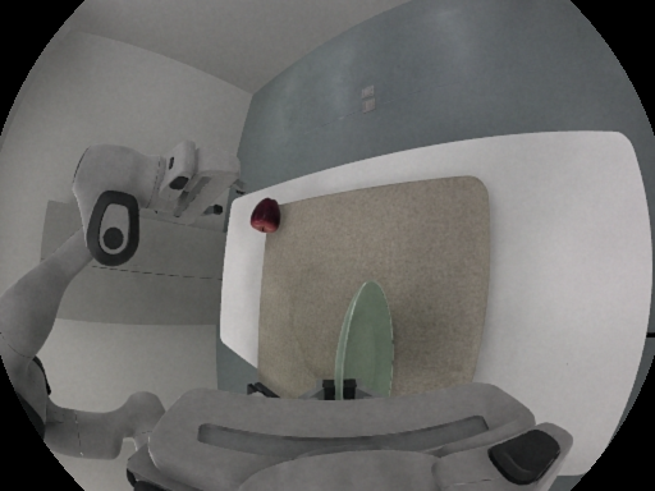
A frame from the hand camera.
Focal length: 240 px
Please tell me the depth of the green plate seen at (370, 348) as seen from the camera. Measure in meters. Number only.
0.260
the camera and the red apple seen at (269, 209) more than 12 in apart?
Yep
